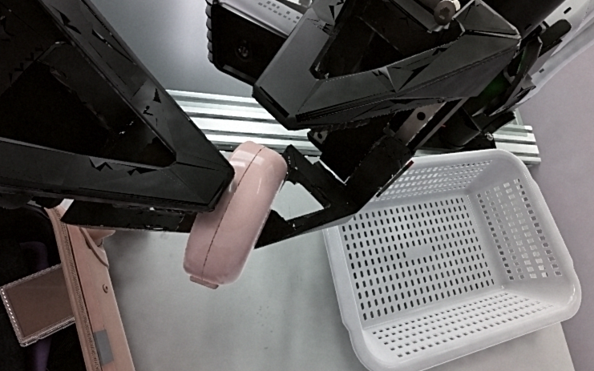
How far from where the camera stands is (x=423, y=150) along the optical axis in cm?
49.7

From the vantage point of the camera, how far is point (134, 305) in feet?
1.199

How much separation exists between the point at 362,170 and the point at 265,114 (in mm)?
353

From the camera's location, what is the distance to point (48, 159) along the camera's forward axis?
0.067m

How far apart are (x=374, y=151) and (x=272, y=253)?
30.4 cm

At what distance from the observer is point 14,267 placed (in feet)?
1.052

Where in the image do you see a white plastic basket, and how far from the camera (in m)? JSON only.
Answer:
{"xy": [558, 291], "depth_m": 0.351}

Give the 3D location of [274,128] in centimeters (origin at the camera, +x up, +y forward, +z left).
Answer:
(9.6, 47.4, 3.3)

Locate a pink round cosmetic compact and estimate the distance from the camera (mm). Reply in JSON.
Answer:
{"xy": [214, 266], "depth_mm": 86}

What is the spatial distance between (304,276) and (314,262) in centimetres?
2.8

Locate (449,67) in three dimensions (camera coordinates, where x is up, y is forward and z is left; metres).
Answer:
(0.033, 0.074, -0.044)

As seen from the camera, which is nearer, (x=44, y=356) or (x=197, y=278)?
(x=197, y=278)

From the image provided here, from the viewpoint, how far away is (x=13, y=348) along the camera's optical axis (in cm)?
29.2

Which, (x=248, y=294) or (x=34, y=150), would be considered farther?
(x=248, y=294)

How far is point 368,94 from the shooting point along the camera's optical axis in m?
0.071

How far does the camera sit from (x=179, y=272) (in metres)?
0.387

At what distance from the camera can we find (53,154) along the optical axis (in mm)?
68

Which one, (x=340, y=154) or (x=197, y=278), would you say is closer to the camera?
(x=197, y=278)

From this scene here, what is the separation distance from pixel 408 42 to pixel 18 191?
0.387 ft
